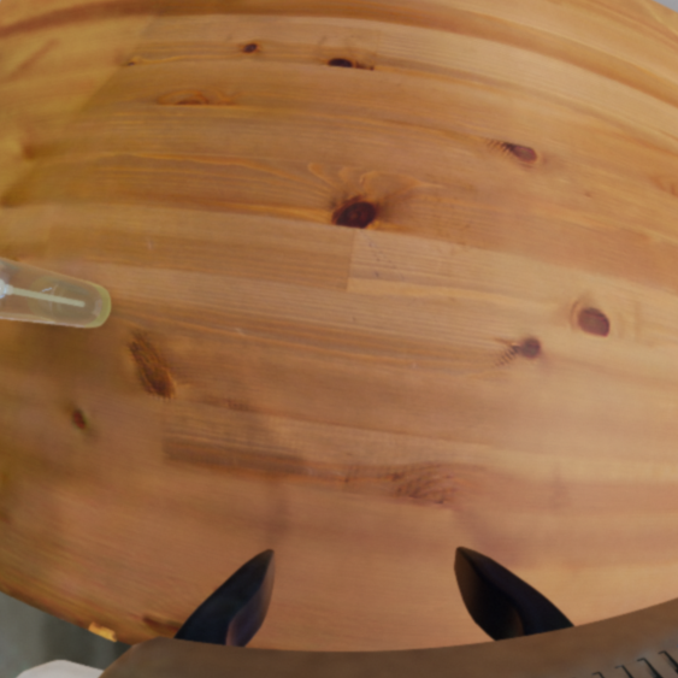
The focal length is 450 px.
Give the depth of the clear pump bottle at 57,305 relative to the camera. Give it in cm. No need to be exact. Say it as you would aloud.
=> twenty-four centimetres
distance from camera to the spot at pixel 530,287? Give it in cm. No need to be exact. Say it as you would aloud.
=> thirty-one centimetres
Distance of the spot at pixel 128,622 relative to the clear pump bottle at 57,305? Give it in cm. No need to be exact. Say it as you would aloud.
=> twenty-seven centimetres
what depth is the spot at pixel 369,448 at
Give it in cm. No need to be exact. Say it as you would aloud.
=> thirty centimetres
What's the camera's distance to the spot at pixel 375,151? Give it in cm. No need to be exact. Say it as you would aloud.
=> thirty-one centimetres
